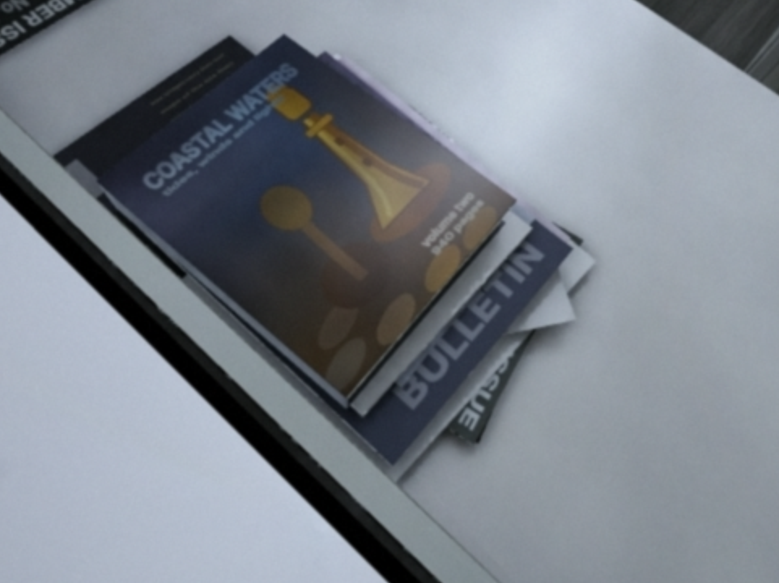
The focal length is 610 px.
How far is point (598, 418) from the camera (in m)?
0.48
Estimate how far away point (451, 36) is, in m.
0.63
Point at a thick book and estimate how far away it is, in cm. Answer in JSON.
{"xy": [349, 240], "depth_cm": 42.8}
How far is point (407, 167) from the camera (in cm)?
45.8
